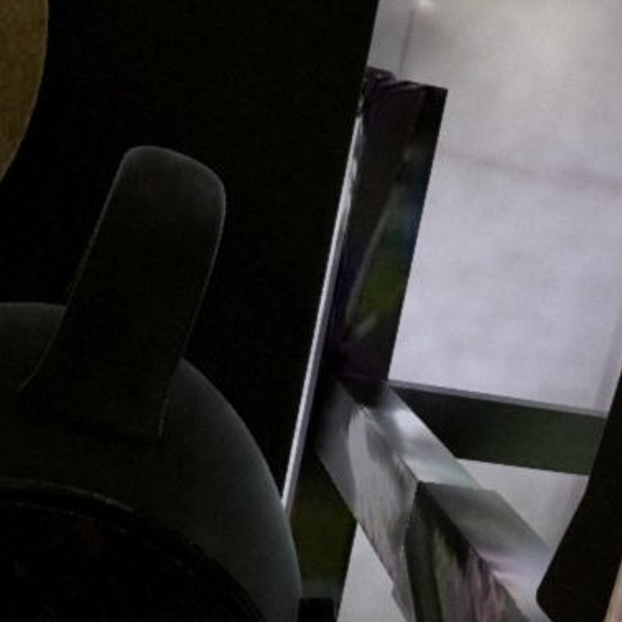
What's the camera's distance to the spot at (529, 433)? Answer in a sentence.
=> From the lens, the spot at (529, 433) is about 107.7 centimetres away.
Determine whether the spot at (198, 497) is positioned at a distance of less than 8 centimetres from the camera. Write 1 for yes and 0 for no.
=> 0
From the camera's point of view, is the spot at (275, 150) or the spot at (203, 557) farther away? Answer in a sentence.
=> Checking the spot at (203, 557) against the spot at (275, 150), the farther from the camera turns out to be the spot at (275, 150).
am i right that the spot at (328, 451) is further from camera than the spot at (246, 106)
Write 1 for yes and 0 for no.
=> 1
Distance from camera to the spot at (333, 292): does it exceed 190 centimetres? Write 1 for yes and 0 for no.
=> 0
